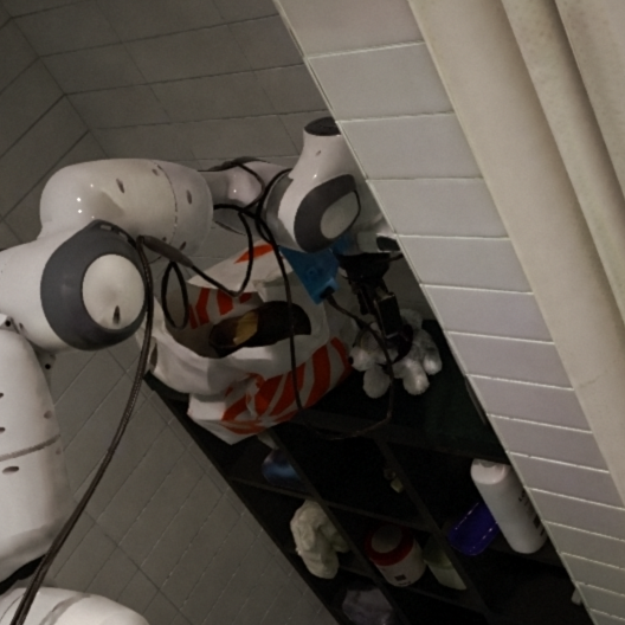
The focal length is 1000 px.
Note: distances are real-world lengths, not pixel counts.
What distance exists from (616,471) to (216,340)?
77.1 centimetres

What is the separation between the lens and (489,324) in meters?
1.09

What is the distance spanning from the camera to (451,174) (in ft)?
3.10

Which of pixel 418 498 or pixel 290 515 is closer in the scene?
pixel 418 498

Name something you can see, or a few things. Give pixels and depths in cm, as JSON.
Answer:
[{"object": "white cloth", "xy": [324, 542], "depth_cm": 189.5}]

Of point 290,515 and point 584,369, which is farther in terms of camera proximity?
point 290,515

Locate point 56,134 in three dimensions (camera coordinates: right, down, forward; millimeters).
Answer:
(-429, -298, 1655)

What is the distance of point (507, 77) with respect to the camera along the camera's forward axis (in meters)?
0.82

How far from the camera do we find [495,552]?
1.79 metres

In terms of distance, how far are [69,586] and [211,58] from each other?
0.94 meters

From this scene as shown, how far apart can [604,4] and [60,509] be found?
2.006ft

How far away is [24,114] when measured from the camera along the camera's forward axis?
5.272ft

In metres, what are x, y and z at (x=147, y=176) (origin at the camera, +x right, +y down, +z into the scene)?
(-0.165, -0.135, 0.989)

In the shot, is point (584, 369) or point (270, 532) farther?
point (270, 532)

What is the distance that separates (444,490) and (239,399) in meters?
0.39

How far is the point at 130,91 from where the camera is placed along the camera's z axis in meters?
1.56

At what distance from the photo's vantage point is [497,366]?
1.14 m

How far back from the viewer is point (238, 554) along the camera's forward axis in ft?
6.73
